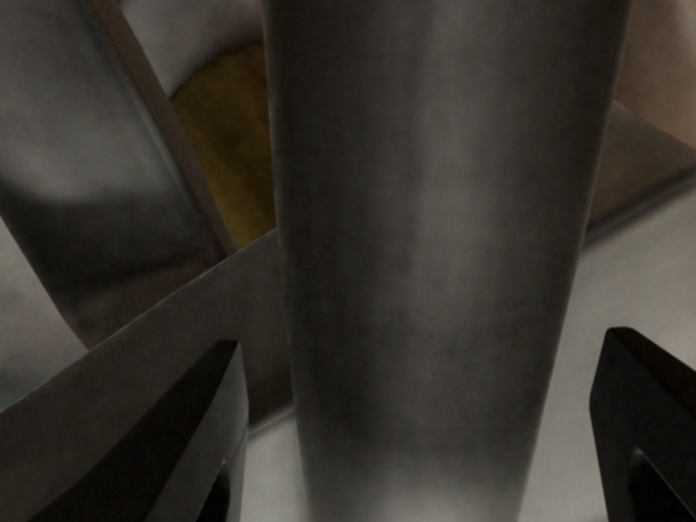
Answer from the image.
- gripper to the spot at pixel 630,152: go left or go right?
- Right
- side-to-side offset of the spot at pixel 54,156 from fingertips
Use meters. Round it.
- Left 0.06 m
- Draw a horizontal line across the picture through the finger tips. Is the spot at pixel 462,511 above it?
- No
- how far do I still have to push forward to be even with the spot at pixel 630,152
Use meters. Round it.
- 0.05 m
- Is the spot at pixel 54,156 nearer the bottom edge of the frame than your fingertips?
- No
